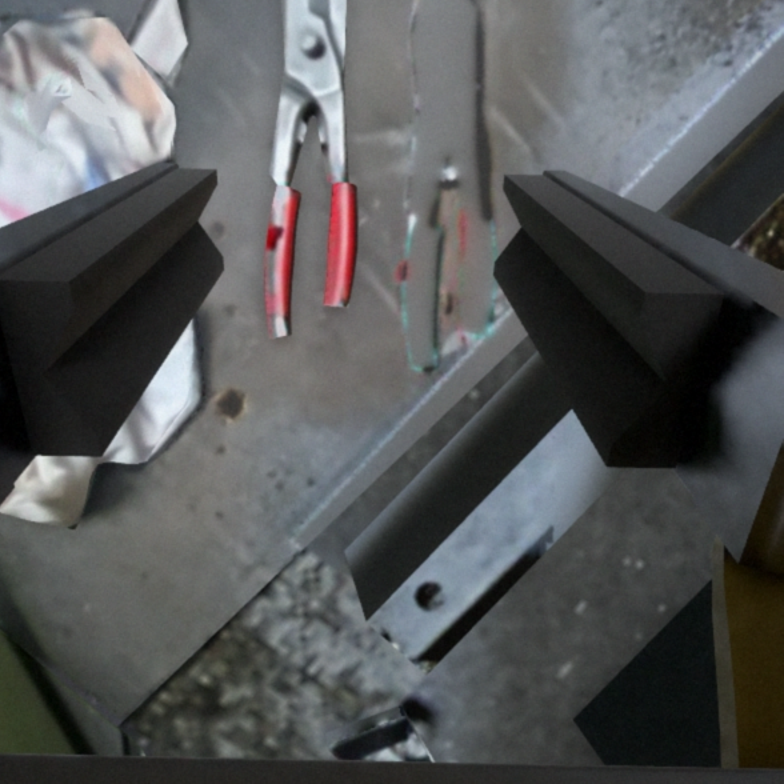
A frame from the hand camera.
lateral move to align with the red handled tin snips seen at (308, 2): Left: 0.03 m.
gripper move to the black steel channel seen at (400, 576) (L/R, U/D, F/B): Right: 0.02 m; down: 0.19 m; forward: 0.10 m.
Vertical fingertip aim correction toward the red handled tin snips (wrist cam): Up.
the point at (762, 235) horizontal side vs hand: Right.
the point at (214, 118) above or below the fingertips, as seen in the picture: Above.
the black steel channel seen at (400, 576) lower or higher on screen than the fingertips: Lower.
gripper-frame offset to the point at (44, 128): Left: 0.13 m; up: 0.00 m; forward: 0.15 m.
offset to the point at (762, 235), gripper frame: Right: 0.19 m; down: 0.05 m; forward: 0.16 m.
